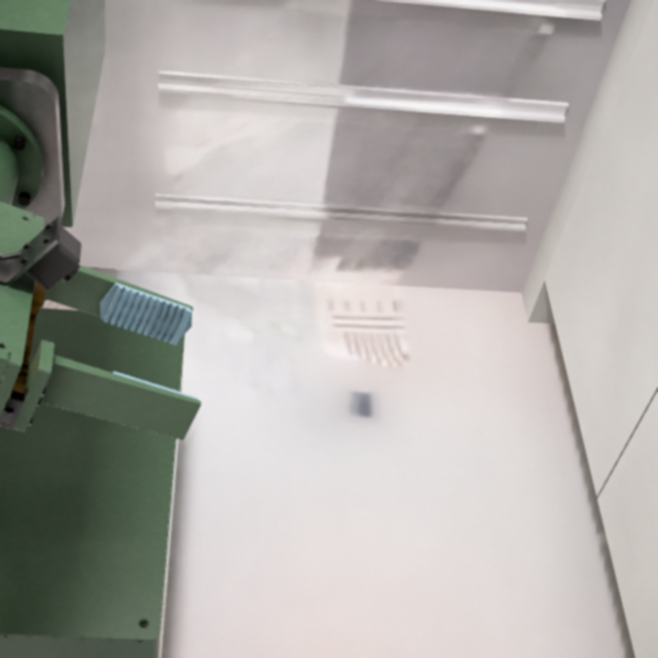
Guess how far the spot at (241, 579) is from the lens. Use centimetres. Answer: 168 cm
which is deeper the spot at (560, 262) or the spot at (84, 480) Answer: The spot at (560, 262)
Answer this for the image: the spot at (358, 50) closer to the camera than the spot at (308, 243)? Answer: Yes
